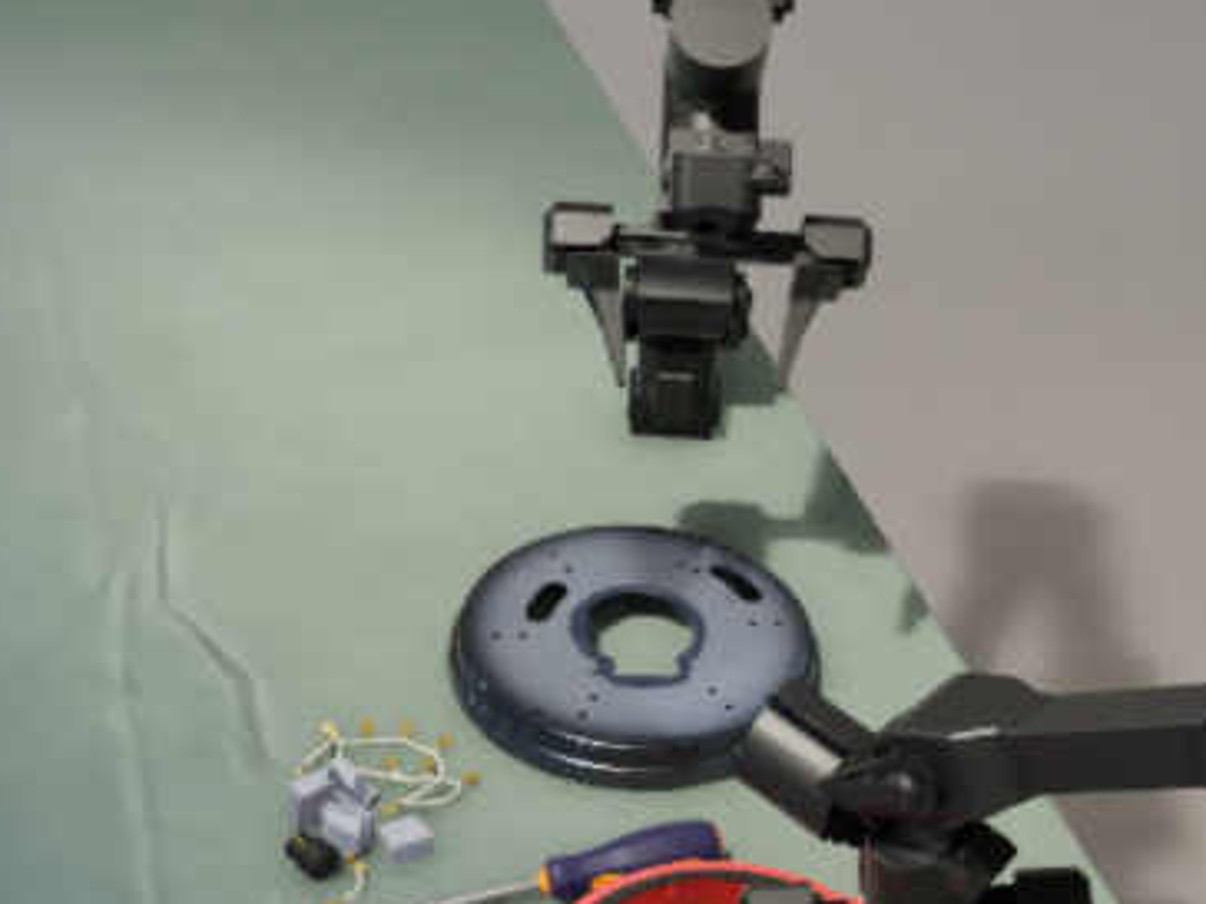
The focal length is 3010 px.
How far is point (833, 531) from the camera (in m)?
2.073
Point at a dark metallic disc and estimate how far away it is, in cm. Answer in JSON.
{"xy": [631, 743], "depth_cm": 183.8}
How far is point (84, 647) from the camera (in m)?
1.911
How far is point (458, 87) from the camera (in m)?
2.515
